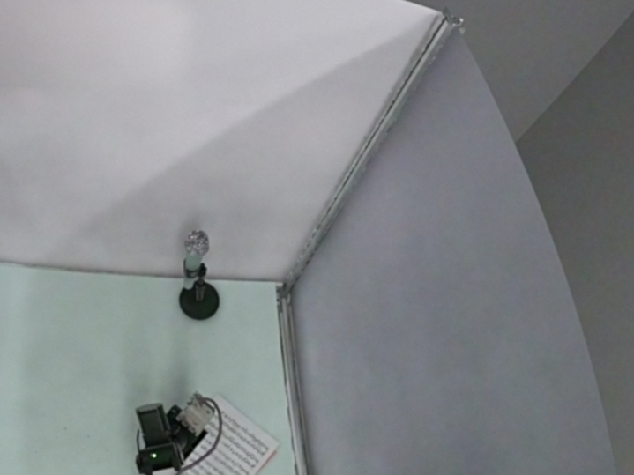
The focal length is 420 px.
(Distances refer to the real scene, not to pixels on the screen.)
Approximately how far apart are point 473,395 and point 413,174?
0.317m

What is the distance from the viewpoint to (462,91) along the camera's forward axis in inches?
18.61

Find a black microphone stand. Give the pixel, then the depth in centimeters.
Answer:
(201, 293), 108.9 centimeters

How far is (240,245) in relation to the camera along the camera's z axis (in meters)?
1.060

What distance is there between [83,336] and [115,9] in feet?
2.885

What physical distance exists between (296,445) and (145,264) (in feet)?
2.138

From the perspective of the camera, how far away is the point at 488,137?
42.7 cm

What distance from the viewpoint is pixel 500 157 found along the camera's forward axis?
0.409 metres

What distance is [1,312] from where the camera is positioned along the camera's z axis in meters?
0.954

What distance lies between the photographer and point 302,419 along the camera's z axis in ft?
3.675

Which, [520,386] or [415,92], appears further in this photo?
[415,92]

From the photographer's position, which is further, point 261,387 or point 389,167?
point 261,387

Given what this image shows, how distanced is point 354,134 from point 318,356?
54.9cm

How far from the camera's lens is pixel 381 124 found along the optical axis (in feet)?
2.161

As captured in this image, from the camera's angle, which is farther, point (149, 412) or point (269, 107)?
point (149, 412)

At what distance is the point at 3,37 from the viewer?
439 mm

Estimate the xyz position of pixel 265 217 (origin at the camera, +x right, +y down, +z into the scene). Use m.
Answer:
(-0.116, -0.045, 0.947)

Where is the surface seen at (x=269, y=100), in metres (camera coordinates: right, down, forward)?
(-0.076, -0.212, 0.627)
